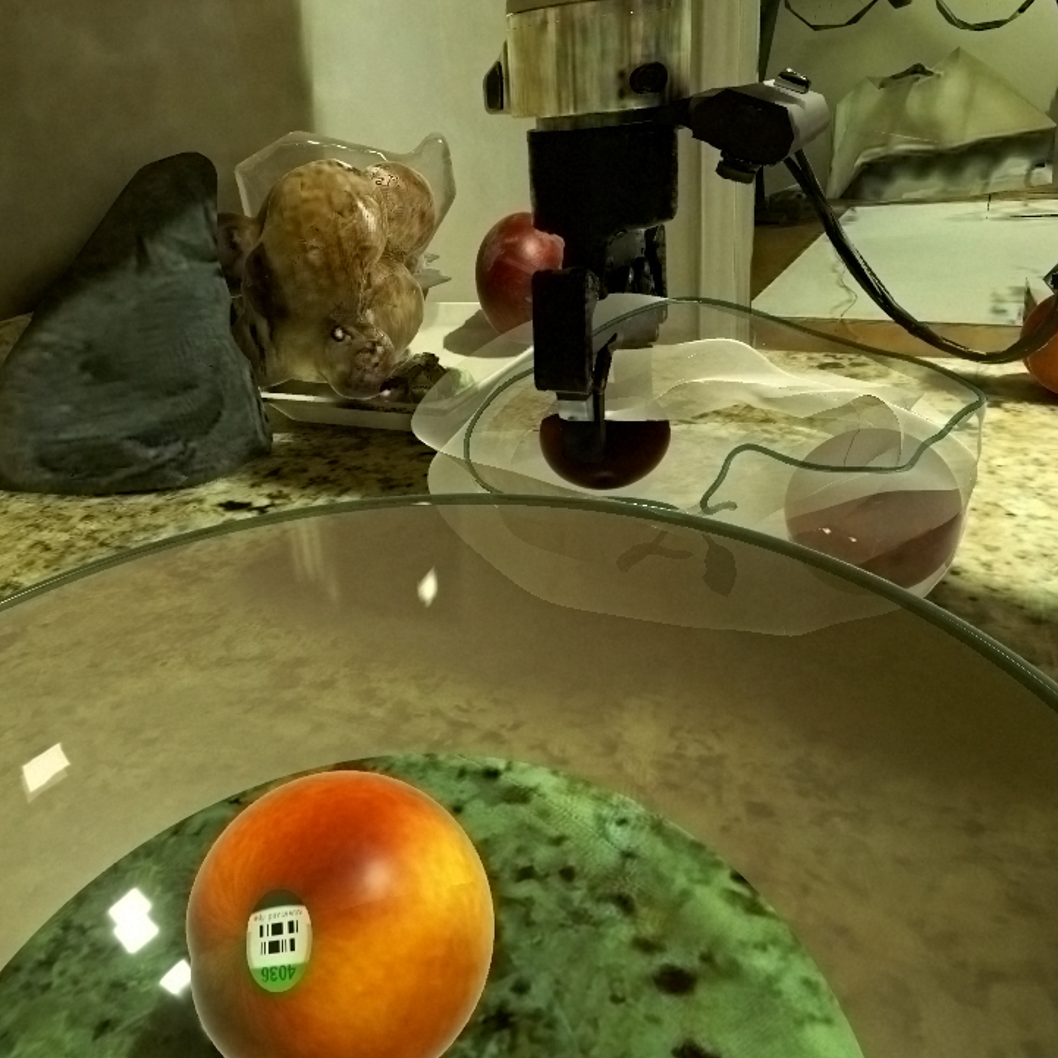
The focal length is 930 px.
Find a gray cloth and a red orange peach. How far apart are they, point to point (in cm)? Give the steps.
Gray cloth: pixel (84, 367), depth ≈ 64.2 cm
Red orange peach: pixel (360, 910), depth ≈ 19.2 cm
Offset across the image ≈ 27.4 cm
Depth offset = 64.2 − 19.2 = 45.0 cm
Total distance = √(offset across the image² + depth offset²) = √(27.4² + 45.0²) = 52.7 cm
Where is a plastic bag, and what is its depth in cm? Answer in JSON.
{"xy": [332, 272], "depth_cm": 64.5}
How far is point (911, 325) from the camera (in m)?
0.500
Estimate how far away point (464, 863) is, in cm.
21.1
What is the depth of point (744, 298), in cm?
205.6
